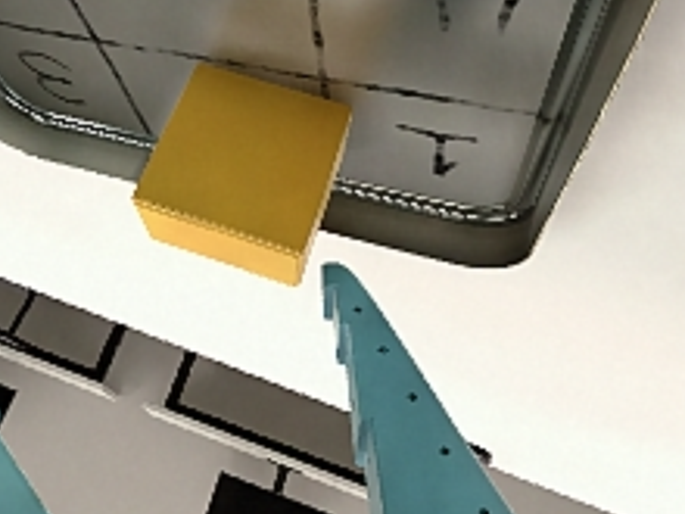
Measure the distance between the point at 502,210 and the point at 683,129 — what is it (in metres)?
0.052

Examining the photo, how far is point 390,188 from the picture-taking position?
0.592 ft

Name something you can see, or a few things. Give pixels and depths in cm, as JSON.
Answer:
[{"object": "yellow block", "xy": [231, 194], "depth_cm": 13.5}]

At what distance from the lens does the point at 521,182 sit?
6.19 inches

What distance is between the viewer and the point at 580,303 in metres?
0.224

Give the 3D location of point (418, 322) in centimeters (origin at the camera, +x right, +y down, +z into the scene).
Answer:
(3.2, 2.6, 30.0)

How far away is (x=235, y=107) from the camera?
142mm

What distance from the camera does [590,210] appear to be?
166 millimetres

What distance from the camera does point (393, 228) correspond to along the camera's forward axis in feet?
0.598

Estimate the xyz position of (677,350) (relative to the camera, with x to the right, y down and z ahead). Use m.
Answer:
(0.111, 0.028, 0.237)

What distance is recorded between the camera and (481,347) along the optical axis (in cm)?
30.6

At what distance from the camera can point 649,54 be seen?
0.112 meters
